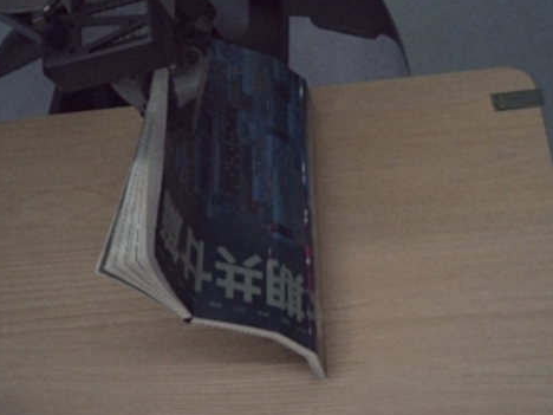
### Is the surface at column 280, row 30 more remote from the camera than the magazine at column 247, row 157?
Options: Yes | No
Yes

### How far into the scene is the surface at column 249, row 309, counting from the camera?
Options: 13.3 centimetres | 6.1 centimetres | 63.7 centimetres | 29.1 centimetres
63.7 centimetres

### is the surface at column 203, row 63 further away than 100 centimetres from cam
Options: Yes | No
No

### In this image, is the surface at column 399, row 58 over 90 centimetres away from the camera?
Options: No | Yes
Yes

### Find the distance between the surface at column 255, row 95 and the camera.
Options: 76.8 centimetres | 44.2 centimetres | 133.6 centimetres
76.8 centimetres

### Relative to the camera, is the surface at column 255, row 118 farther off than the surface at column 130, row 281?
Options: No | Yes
Yes

